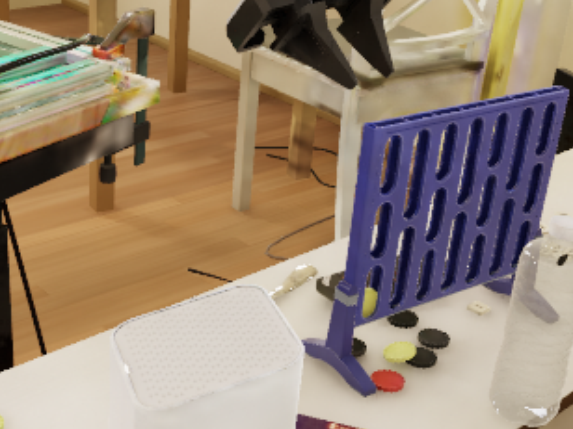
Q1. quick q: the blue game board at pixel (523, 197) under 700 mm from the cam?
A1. Nope

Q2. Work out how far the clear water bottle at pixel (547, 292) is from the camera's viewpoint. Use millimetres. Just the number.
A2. 881

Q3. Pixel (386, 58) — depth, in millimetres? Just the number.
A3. 935

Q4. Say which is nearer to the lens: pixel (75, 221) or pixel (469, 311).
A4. pixel (469, 311)

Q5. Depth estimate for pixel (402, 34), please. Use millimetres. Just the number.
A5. 2680

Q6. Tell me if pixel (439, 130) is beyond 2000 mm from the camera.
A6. Nope

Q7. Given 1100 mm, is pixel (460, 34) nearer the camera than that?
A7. Nope

